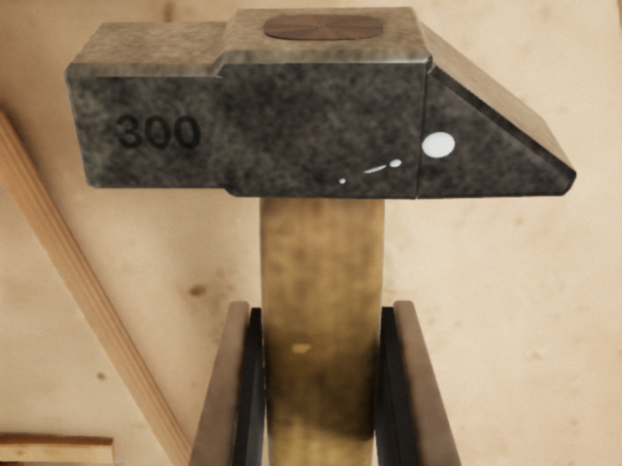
Does the wooden handled hammer seen at (x=357, y=108) appear closer to the camera than the spot at pixel (x=348, y=427) in this picture?
A) No
B) Yes
=> B
If I'm looking through this camera, how far away is the spot at pixel (x=7, y=249)?
A) 20 cm
B) 13 cm
=> A
Between the spot at pixel (x=431, y=104) and the wooden handled hammer seen at (x=357, y=108), how far is it (centimeters)? Round it.
=> 1 cm
From this vantage point, how far off is the spot at pixel (x=431, y=104)?
A) 3 cm
B) 2 cm
C) 6 cm
D) 10 cm
=> D
Answer this for the image: the spot at pixel (x=576, y=121) closer to the camera than the spot at pixel (x=523, y=415)?
A) No
B) Yes
=> B
Which is farther away in this picture, the spot at pixel (x=529, y=369) or the spot at pixel (x=369, y=376)?
A) the spot at pixel (x=529, y=369)
B) the spot at pixel (x=369, y=376)
=> A
Give an estimate of the distance between the spot at pixel (x=7, y=249) and the spot at pixel (x=529, y=369).
A) 12 cm
B) 17 cm
C) 5 cm
D) 8 cm
=> B
